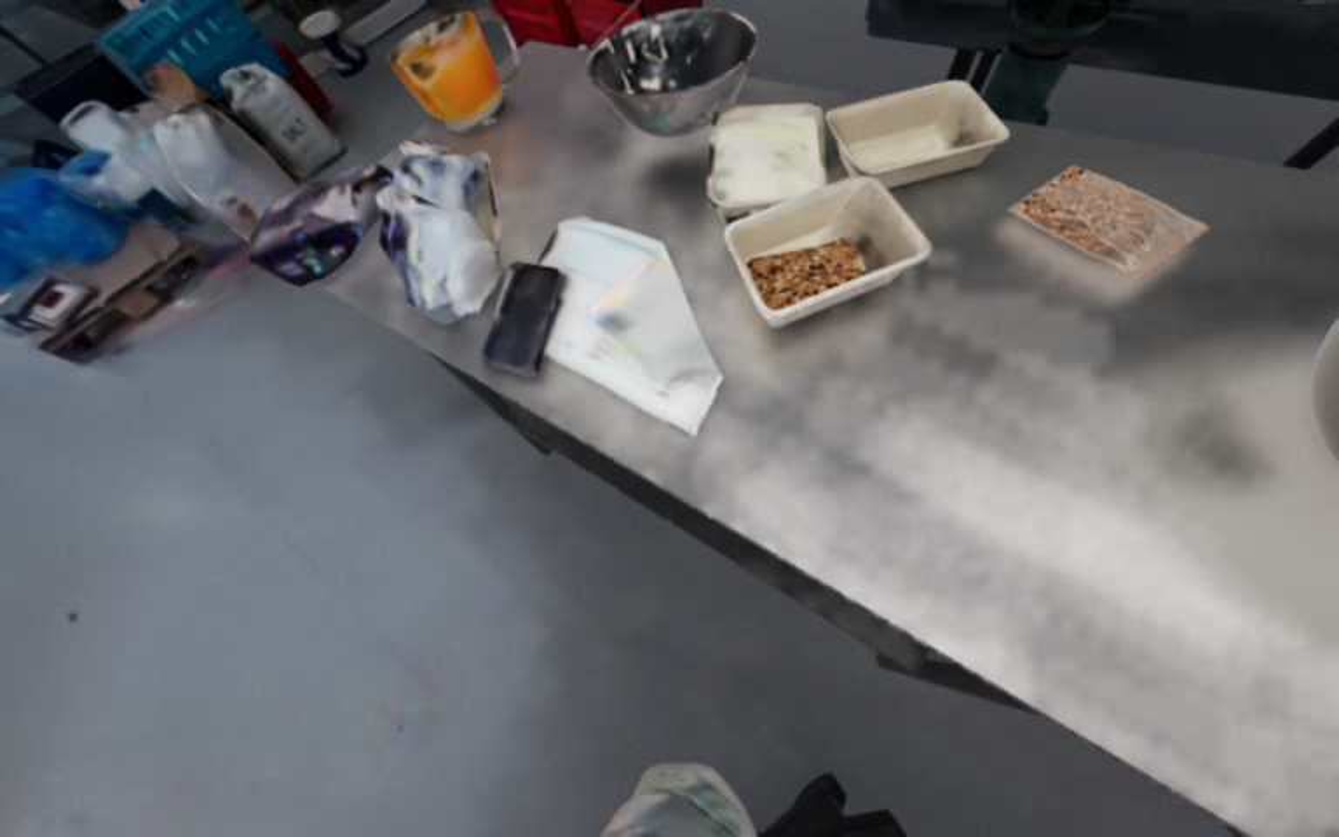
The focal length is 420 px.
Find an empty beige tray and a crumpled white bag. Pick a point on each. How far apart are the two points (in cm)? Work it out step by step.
Empty beige tray: at (916, 154), depth ≈ 52.1 cm
Crumpled white bag: at (436, 276), depth ≈ 44.8 cm
Gap in the image plane ≈ 58.6 cm
Depth gap = 52.1 − 44.8 = 7.3 cm
Total distance = √(gap in the image plane² + depth gap²) = √(58.6² + 7.3²) = 59.1 cm
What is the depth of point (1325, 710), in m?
0.257
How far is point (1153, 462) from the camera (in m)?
0.332
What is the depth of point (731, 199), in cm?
47.1
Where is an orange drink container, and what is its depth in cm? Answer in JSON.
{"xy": [468, 79], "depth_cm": 63.6}
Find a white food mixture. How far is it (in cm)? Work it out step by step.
Pixel: (790, 164)
Edges: (716, 164), (819, 155)
Apparent size = √((819 − 716)² + (164 − 155)²) = 103 px
Physical size ≈ 11.6 cm
Depth = focal length × physical size / apparent size = 420 × 11.6 / 103 = 47.3 cm
